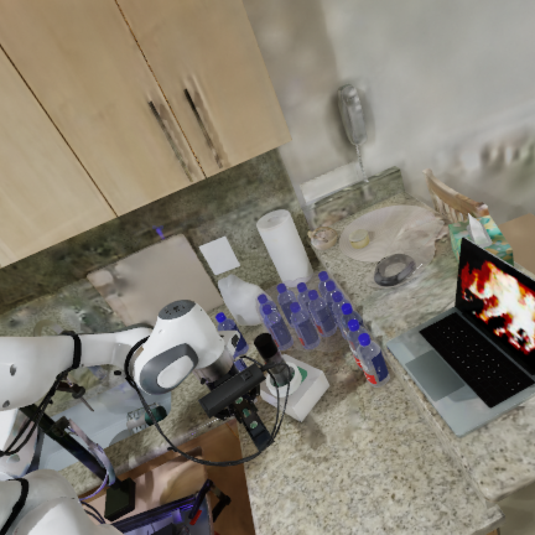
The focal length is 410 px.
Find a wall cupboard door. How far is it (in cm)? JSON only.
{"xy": [204, 40], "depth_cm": 103.0}
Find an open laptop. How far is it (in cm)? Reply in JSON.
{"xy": [474, 343], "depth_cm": 98.5}
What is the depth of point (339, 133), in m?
1.591
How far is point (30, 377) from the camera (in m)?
0.591
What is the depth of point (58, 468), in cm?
157.5
